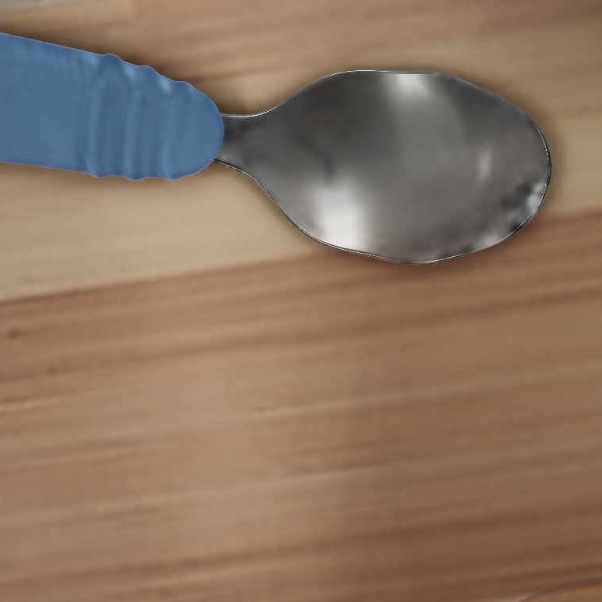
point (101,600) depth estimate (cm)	15.3
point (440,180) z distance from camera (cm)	15.3
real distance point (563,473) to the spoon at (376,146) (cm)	6.2
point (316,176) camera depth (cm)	15.6
